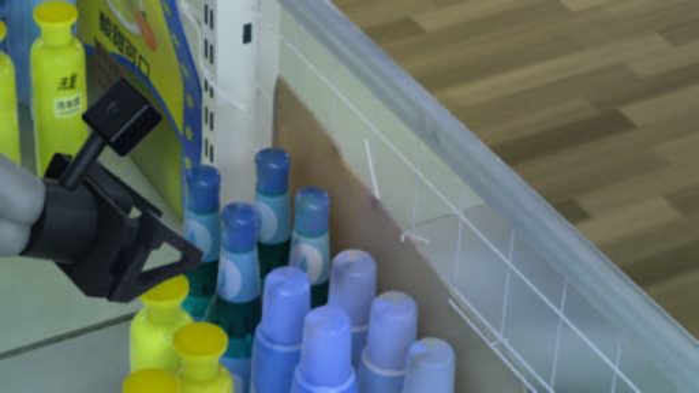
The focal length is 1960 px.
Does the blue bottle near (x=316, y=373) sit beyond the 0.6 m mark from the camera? yes
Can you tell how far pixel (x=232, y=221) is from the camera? That's 1.46 m.
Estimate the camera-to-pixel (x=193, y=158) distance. Depth: 1.78 m.
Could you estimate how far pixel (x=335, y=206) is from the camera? I'd estimate 1.54 m.
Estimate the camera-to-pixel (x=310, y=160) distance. 1.56 m, roughly.
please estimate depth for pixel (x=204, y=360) 1.42 m.
